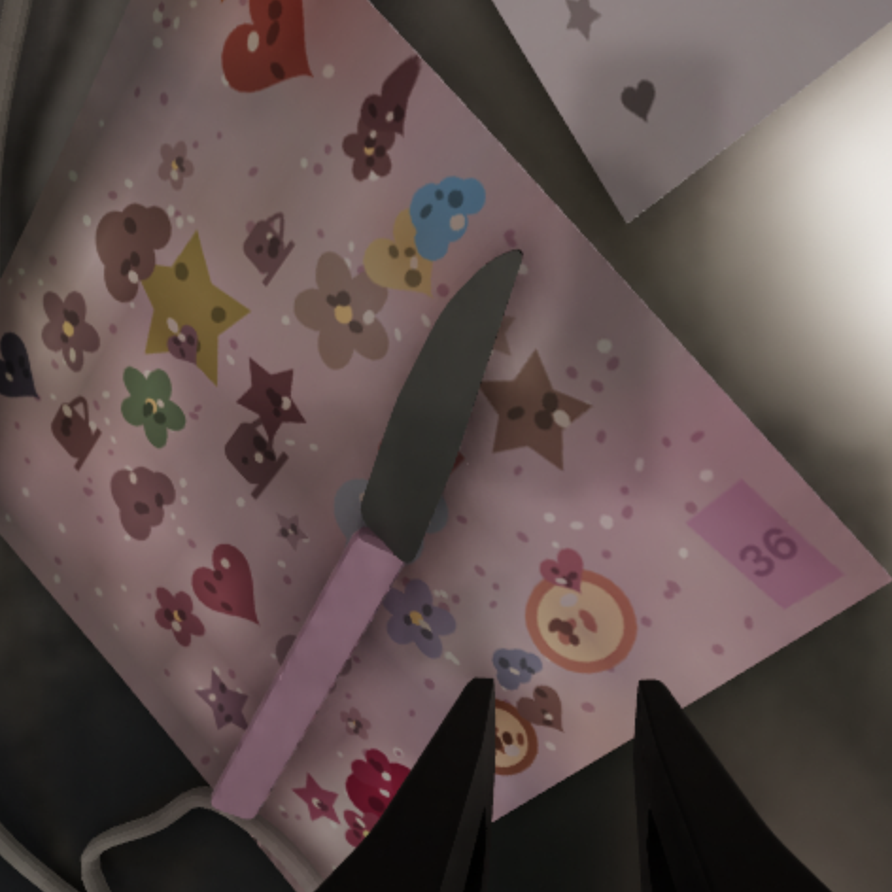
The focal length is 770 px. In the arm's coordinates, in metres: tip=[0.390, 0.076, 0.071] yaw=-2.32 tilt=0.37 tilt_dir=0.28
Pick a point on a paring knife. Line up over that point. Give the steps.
Paring knife: at (411, 460)
Where the gripper would land: (667, 511)
Error right in the picture ≈ -0.061 m
Error up in the picture ≈ 0.007 m
Picture right, in the arm's axes = (cos(yaw), sin(yaw)) = (cos(-2.32), sin(-2.32)) = (-0.681, -0.732)
Picture up, in the arm's axes = (-sin(yaw), cos(yaw)) = (0.732, -0.681)
Move = error right × picture right + error up × picture up = -0.061 × (-0.681, -0.732) + 0.007 × (0.732, -0.681) = (0.047, 0.040) m
New position = tip + move = (0.390, 0.076) + (0.047, 0.040) = (0.437, 0.116) m
Distance to move = √(0.047² + 0.040²) = 0.062 m
Lined up before moving (within 0.02 m)? 0.062 ≥ 0.02, so no
